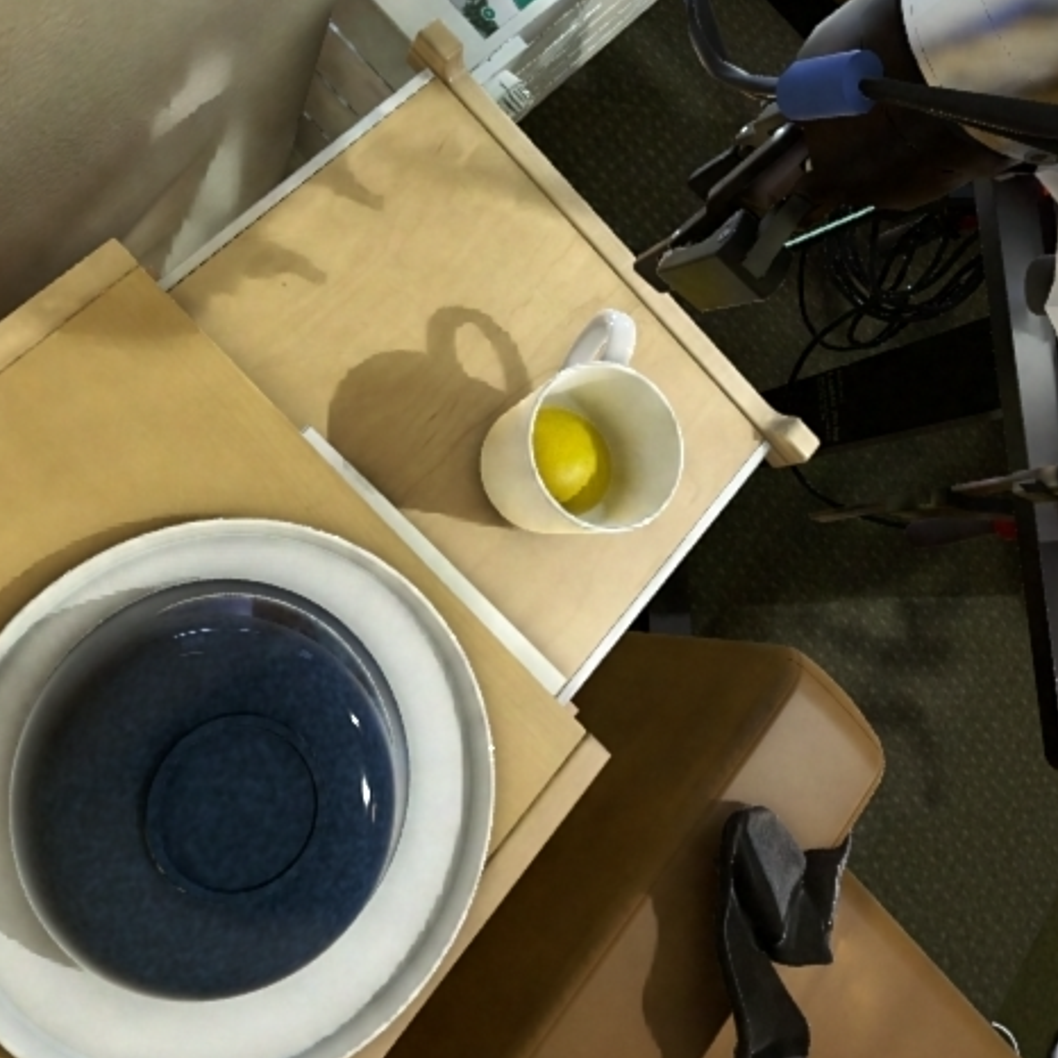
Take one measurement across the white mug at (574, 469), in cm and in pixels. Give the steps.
Real size ~ 11.2 cm
Opposite edges: (522, 528), (653, 384)
Size in pixels = sqrt((653 - 522)**2 + (528 - 384)**2) = 195 px
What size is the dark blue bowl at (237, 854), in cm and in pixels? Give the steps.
Real size ~ 17.1 cm
Opposite edges: (69, 651), (347, 929)
Size in pixels = sqrt((347 - 69)**2 + (929 - 651)**2) = 393 px
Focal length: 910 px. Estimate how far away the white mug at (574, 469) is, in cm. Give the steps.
Depth = focal length * real size / size in pixels = 910 * 11.2 / 195 = 52.3 cm
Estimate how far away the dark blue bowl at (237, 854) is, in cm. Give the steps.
Depth = focal length * real size / size in pixels = 910 * 17.1 / 393 = 39.6 cm
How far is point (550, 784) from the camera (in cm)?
49.9
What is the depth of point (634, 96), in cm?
149.6
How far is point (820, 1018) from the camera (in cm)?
81.2
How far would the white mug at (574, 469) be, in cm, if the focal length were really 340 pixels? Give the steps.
Depth = focal length * real size / size in pixels = 340 * 11.2 / 195 = 19.5 cm
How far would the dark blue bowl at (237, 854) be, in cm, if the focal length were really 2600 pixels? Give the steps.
Depth = focal length * real size / size in pixels = 2600 * 17.1 / 393 = 113.1 cm
